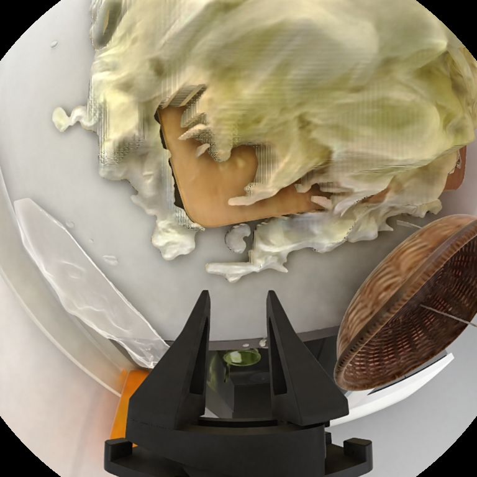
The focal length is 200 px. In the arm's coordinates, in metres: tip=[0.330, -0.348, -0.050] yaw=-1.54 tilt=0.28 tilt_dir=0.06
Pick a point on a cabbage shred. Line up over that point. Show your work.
Cabbage shred: pixel (234, 240)
Where the gripper would land: (238, 255)
Error right in the picture ≈ -0.004 m
Error up in the picture ≈ 0.016 m
Picture right, in the arm's axes = (cos(yaw), sin(yaw)) = (cos(-1.54), sin(-1.54)) = (0.031, -1.000)
Picture up, in the arm's axes = (-sin(yaw), cos(yaw)) = (1.000, 0.031)
Move = error right × picture right + error up × picture up = -0.004 × (0.031, -1.000) + 0.016 × (1.000, 0.031) = (0.016, 0.004) m
Target = tip + move = (0.330, -0.348) + (0.016, 0.004) = (0.346, -0.344) m
Distance to move = √(0.016² + 0.004²) = 0.016 m
Lined up already (within 0.02 m)? 0.016 < 0.02, so yes
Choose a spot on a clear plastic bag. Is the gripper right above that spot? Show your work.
Clear plastic bag: pixel (85, 300)
Where the gripper would land: (238, 255)
Error right in the picture ≈ -0.155 m
Error up in the picture ≈ -0.045 m
Picture right, in the arm's axes = (cos(yaw), sin(yaw)) = (cos(-1.54), sin(-1.54)) = (0.031, -1.000)
Picture up, in the arm's axes = (-sin(yaw), cos(yaw)) = (1.000, 0.031)
Move = error right × picture right + error up × picture up = -0.155 × (0.031, -1.000) + (-0.045) × (1.000, 0.031) = (-0.050, 0.154) m
Target = tip + move = (0.330, -0.348) + (-0.050, 0.154) = (0.280, -0.194) m
Distance to move = √((-0.050)² + 0.154²) = 0.162 m
Lined up (within 0.02 m)? 0.162 ≥ 0.02, so no
